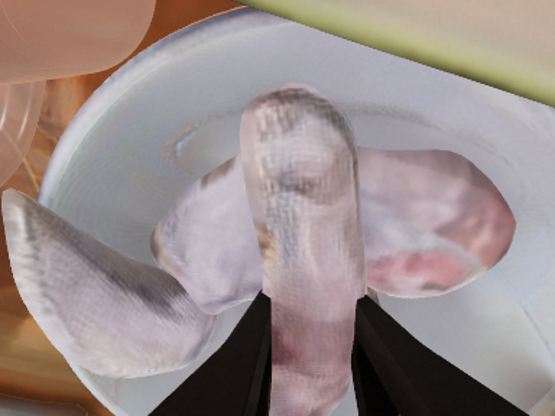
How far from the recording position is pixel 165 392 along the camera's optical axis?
0.432ft

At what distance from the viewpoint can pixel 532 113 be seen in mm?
77

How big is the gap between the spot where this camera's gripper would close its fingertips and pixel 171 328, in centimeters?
4.7

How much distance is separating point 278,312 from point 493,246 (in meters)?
0.069

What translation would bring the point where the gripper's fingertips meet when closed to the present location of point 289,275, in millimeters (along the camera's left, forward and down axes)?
(7, -18, -12)

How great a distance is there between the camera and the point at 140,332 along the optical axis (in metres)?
0.104

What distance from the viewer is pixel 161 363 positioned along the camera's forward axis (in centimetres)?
11.2

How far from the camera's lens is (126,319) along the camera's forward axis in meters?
0.100

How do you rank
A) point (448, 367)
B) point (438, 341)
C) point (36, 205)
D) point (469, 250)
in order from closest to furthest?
1. point (448, 367)
2. point (36, 205)
3. point (469, 250)
4. point (438, 341)

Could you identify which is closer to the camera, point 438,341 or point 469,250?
point 469,250

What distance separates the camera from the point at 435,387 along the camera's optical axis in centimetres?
5.3

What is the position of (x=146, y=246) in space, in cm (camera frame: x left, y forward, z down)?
(4.7, 12.6, 1.4)

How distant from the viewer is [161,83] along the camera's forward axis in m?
0.081

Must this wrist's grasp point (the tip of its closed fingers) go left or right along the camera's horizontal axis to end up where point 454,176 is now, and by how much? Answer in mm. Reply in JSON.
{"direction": "right", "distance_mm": 40}

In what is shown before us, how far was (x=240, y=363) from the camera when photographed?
0.061 m

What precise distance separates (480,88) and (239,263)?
0.275 feet

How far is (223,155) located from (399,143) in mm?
60

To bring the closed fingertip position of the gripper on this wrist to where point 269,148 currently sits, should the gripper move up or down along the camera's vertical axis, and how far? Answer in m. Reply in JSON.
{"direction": "up", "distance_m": 0.042}

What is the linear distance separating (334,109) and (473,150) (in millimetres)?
49

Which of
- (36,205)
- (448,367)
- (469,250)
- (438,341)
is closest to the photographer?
(448,367)

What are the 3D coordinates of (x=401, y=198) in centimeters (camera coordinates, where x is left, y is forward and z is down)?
(-3.5, 9.8, -0.3)

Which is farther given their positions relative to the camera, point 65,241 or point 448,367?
point 65,241

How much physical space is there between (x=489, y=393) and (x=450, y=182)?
59 millimetres

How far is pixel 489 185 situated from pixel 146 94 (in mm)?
98

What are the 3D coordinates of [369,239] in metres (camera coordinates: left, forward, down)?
(-0.028, 0.106, 0.010)

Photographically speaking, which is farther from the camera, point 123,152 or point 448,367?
point 123,152

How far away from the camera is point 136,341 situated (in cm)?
10.2
